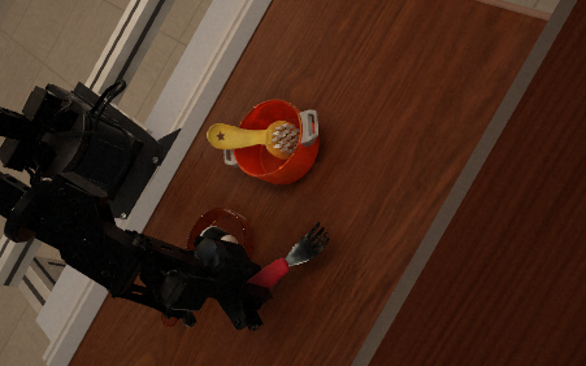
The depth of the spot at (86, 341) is 72.7 cm.
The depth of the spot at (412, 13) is 58.6 cm.
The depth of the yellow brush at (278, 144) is 58.8 cm.
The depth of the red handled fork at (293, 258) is 55.0 cm.
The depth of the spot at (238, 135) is 61.4 cm.
